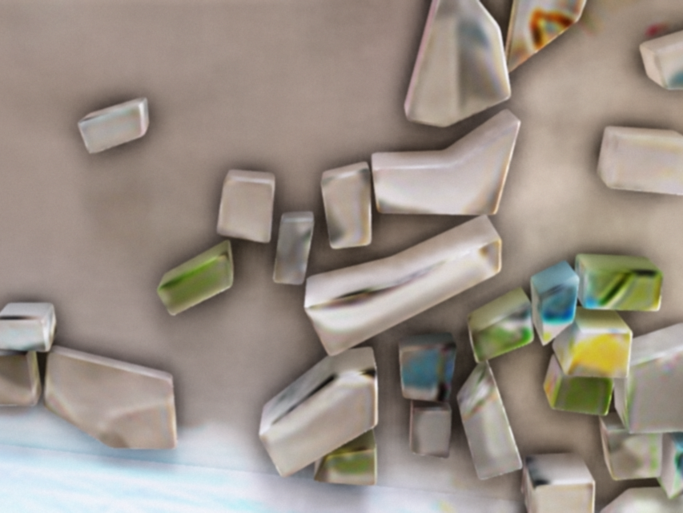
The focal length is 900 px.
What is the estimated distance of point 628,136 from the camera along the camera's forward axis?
14.8 centimetres

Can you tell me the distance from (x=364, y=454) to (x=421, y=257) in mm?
40

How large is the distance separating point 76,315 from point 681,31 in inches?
4.61

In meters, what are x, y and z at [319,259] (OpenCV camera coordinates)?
(-0.004, 0.001, 0.164)

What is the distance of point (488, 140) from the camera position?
0.145 m

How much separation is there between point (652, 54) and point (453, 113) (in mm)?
33

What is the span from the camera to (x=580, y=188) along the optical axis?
0.526ft

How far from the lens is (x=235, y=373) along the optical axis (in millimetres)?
172

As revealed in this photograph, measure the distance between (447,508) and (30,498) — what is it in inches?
3.20

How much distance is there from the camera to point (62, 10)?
0.479 ft

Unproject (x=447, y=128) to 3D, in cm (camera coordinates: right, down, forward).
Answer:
(1.8, -2.2, 15.5)

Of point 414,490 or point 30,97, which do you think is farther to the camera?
point 414,490

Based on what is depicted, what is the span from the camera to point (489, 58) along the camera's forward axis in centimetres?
14.2

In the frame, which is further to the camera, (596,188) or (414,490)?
(414,490)

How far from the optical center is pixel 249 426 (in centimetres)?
17.7

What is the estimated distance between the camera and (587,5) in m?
0.148

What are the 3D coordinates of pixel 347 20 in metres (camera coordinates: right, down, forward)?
(0.001, -0.039, 0.148)

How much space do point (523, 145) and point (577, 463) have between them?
0.213ft

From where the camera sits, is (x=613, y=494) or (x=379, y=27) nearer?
(x=379, y=27)

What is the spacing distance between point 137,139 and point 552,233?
76 mm

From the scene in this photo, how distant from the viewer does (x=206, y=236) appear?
6.37 inches
